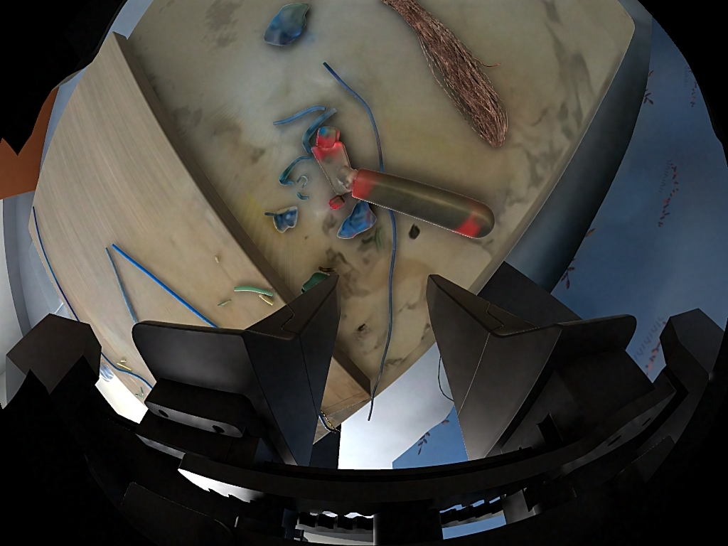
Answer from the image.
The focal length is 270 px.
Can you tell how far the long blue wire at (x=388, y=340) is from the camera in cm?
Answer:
28.2
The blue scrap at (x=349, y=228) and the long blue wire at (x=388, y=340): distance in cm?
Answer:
12.9
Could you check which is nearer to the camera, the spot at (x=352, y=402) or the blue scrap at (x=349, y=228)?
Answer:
blue scrap at (x=349, y=228)
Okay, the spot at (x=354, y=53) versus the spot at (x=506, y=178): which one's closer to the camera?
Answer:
spot at (x=354, y=53)
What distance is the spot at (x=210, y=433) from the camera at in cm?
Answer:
3.8
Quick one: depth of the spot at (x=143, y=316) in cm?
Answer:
25.0
